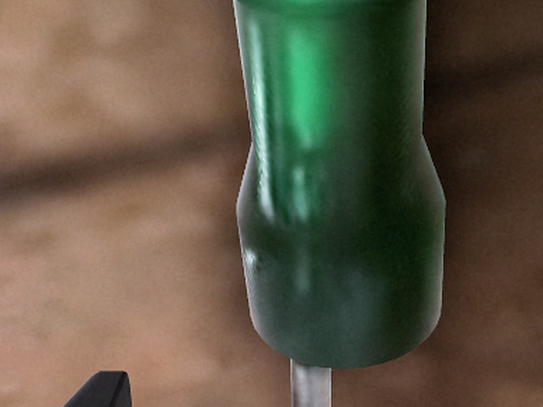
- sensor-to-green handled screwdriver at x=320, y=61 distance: 9.9 cm.
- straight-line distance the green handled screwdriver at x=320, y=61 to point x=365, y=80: 0.4 cm.
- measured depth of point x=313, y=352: 11.5 cm.
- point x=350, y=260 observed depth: 10.8 cm.
